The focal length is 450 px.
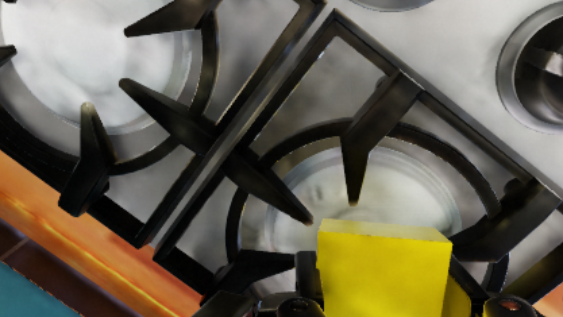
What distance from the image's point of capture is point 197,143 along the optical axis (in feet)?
0.574

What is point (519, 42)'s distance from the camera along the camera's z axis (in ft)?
0.525

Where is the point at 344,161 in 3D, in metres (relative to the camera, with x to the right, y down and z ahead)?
(0.024, 0.001, 0.167)

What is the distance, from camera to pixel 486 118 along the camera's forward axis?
0.572 feet

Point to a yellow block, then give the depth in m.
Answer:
[389,277], 0.142 m

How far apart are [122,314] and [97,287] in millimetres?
21

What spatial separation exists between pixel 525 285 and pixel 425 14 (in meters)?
0.119

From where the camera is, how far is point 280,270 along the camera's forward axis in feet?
0.620

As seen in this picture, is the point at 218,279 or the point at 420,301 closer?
the point at 420,301

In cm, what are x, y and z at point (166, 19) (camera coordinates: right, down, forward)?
(-4.1, -5.0, 16.0)

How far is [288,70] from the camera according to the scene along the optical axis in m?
0.176

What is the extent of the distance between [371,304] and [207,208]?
9.2 cm

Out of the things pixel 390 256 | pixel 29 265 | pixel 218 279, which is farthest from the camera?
pixel 29 265

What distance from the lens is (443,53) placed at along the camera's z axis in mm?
169

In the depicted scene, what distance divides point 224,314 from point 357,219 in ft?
0.310

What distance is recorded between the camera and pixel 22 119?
209 mm

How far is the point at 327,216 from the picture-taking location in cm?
19.1

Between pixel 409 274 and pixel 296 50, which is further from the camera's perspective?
pixel 296 50
